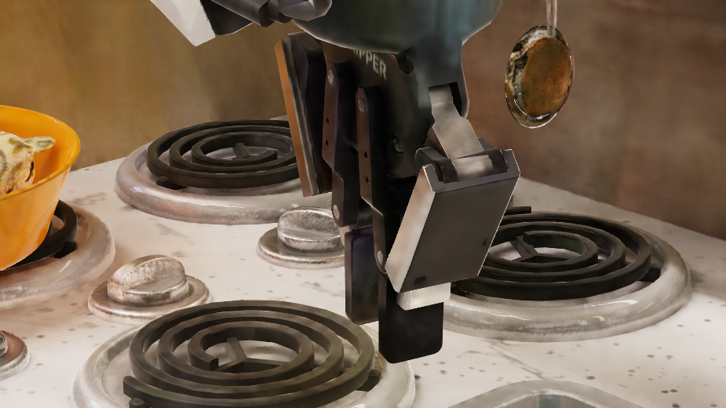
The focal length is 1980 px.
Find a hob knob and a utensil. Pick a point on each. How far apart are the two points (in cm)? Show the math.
Hob knob: at (161, 278), depth: about 86.9 cm
Utensil: at (530, 86), depth: about 92.5 cm
Difference in the image plane: about 19.0 cm
Depth difference = 92.5 - 86.9 = 5.6 cm
Total distance = sqrt(difference in the image plane^2 + depth difference^2) = sqrt(19.0^2 + 5.6^2) = 19.8 cm
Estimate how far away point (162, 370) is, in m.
0.774
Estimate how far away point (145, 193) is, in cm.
98.6
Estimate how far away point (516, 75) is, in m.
0.931
